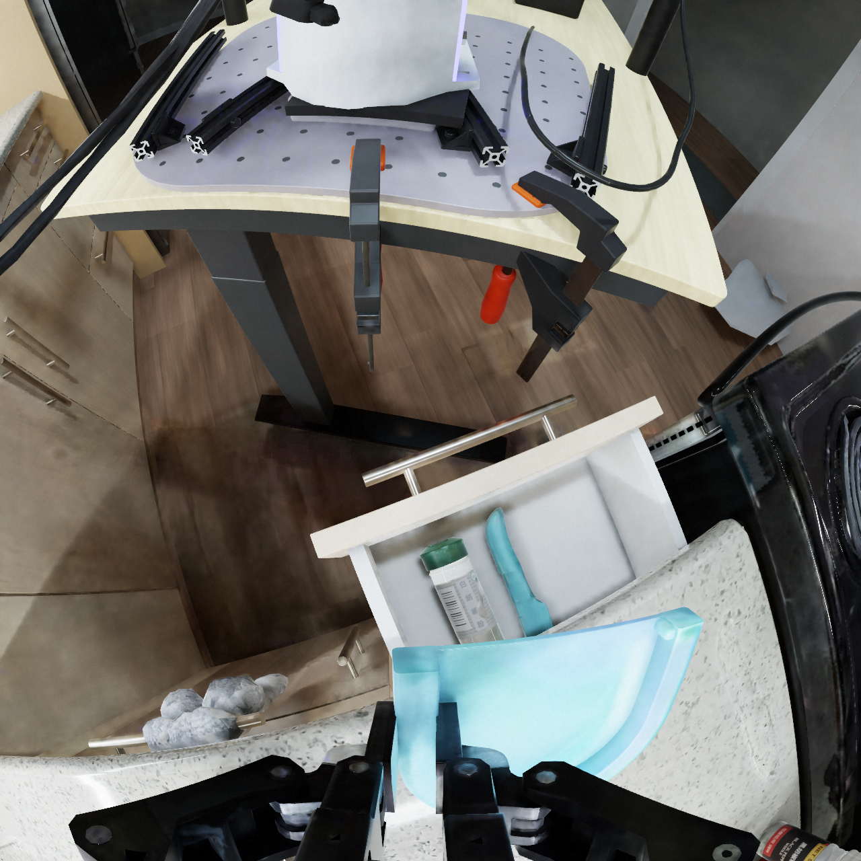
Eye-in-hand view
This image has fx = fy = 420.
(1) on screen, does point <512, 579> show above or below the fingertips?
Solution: above
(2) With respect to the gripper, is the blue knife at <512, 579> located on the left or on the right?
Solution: right
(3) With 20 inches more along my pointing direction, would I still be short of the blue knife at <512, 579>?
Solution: no
